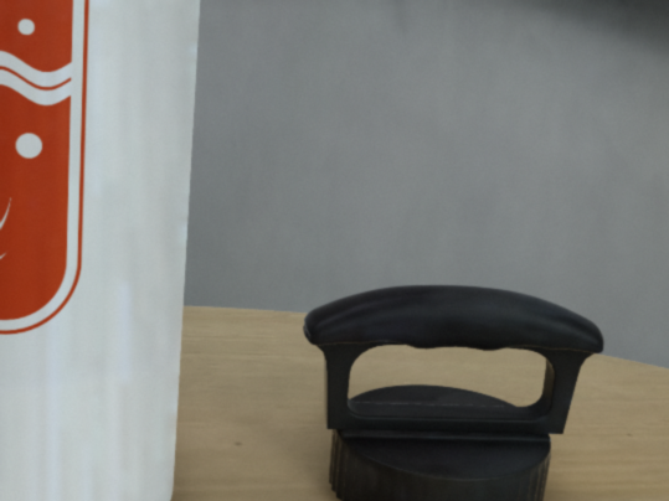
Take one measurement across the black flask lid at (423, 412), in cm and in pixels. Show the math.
True size ≈ 7.6 cm
Edges: (324, 412), (568, 412)
Size in the image = 568 - 324 = 244 px
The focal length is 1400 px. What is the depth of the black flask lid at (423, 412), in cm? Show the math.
Depth = focal length * true size / size in the image = 1400 * 7.6 / 244 = 43.6 cm
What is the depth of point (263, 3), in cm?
108.4
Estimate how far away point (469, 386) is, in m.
0.523
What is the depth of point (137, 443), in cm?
37.9
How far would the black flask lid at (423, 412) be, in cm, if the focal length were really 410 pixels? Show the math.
Depth = focal length * true size / size in the image = 410 * 7.6 / 244 = 12.8 cm
